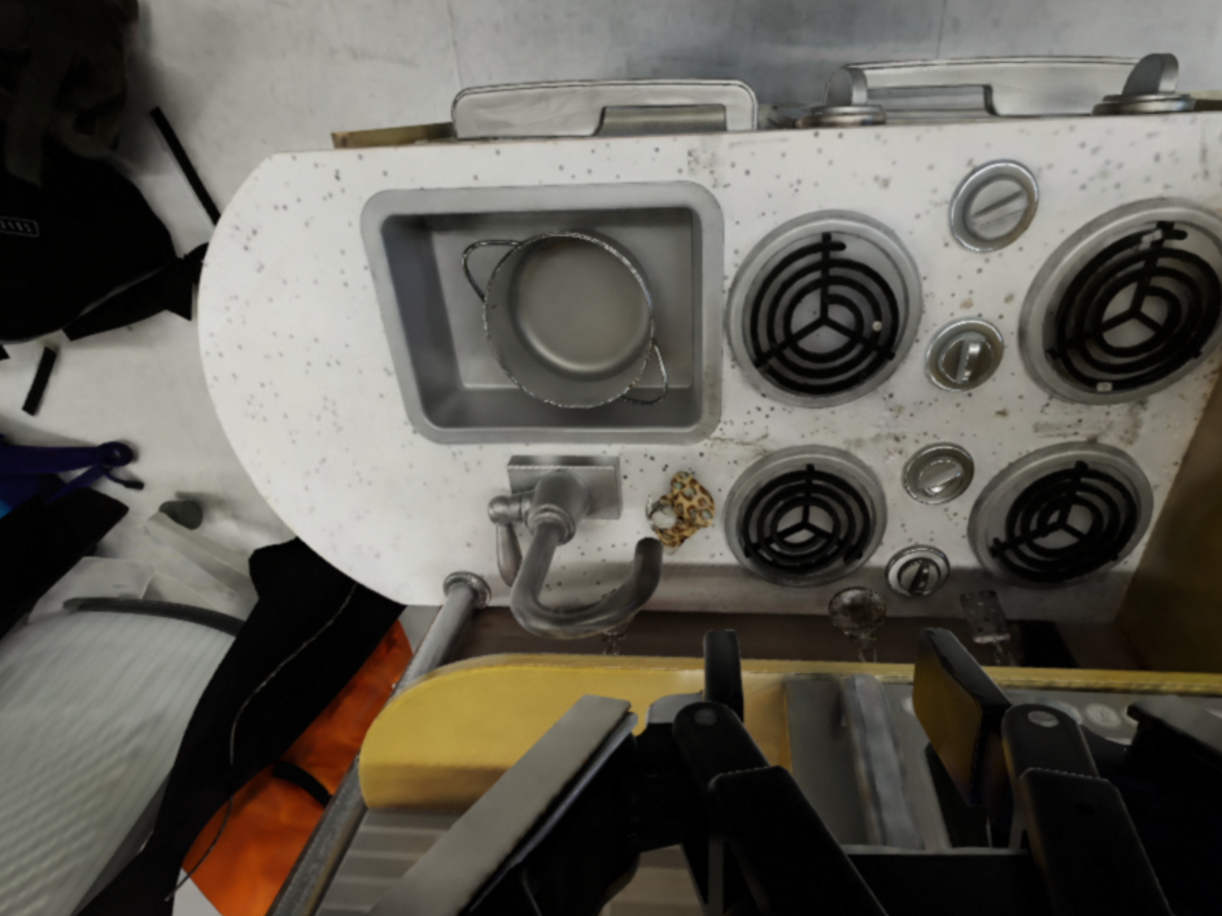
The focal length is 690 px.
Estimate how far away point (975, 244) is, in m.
0.449
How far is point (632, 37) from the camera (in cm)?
86.8
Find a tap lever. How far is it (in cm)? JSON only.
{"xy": [502, 505], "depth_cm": 54.2}
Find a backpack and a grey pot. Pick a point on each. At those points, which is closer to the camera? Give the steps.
Backpack: pixel (17, 55), depth ≈ 82.4 cm
Grey pot: pixel (598, 342), depth ≈ 57.7 cm
Comparison: 57.7 < 82.4
Closer: grey pot
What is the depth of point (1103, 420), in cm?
51.1
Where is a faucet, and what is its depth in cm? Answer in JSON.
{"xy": [594, 623], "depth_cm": 41.2}
